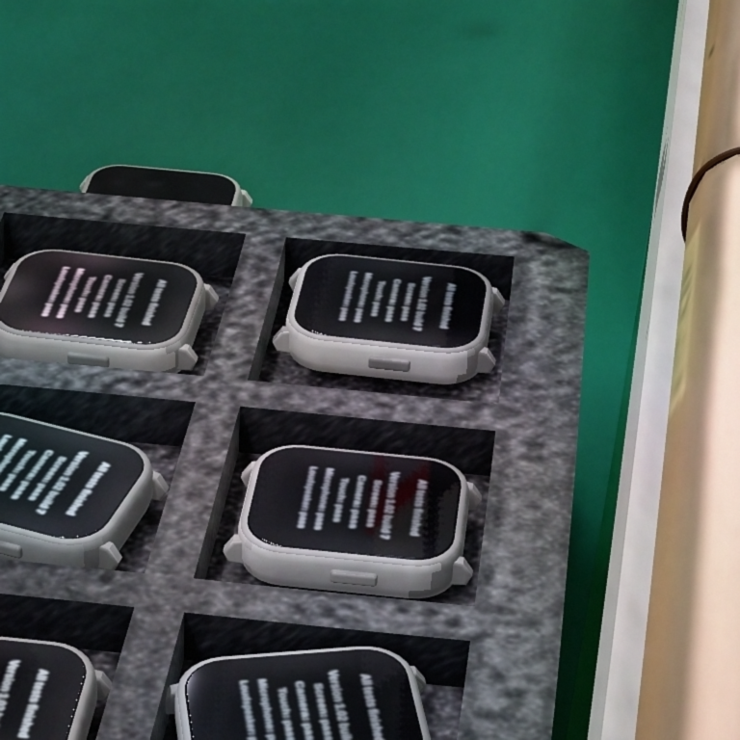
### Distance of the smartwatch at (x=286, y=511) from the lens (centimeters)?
about 54.4 cm

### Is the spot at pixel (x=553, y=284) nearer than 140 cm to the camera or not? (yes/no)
yes

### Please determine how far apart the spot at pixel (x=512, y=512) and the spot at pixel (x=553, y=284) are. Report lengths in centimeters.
about 8.9 cm

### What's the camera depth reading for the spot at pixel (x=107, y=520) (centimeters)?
about 53.9 cm

